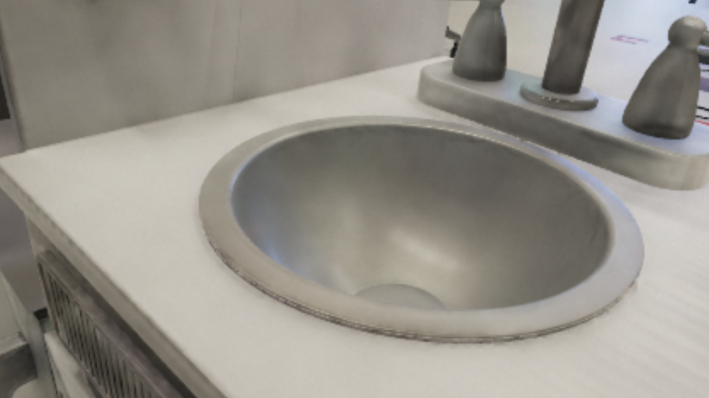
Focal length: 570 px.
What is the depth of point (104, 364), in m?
0.208
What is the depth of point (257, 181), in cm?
24.7
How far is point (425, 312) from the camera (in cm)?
15.9
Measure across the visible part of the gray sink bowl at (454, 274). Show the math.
Real size ≈ 15.4 cm
Opposite edges: (199, 201), (644, 257)
Apparent size = sqrt((644 - 199)^2 + (257 - 201)^2) = 449 px
